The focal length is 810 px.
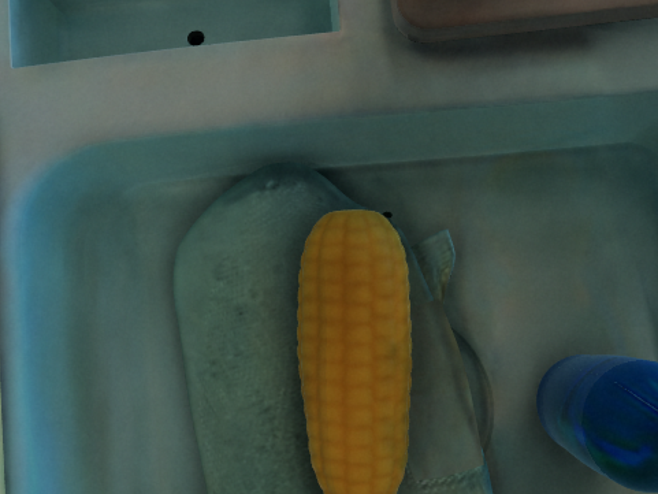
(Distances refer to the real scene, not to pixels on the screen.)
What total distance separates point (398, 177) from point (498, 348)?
0.07 m

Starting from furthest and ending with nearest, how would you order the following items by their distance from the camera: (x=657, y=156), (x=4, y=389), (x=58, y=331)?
(x=657, y=156), (x=58, y=331), (x=4, y=389)

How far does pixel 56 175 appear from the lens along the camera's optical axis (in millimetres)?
226

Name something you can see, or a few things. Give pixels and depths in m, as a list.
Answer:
- yellow corn [375,325]: 0.229 m
- blue bottle [639,441]: 0.194 m

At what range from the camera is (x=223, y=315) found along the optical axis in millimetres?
257

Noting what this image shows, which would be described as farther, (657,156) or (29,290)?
(657,156)

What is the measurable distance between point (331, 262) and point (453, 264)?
0.184ft

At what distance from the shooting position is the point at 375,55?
0.718 ft

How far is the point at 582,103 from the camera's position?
0.22 metres

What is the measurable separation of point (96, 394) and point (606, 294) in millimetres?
168

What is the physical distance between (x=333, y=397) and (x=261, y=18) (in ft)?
0.40

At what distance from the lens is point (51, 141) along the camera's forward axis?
218 millimetres

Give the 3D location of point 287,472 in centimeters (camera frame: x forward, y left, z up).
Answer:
(25.5, 1.3, -6.9)

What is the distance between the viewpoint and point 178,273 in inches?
10.38

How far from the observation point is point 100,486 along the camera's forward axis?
0.26 meters

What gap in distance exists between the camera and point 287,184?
0.26 metres

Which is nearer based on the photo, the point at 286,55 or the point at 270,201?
the point at 286,55

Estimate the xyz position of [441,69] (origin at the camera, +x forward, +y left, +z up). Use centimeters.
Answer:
(21.8, -3.0, 4.9)
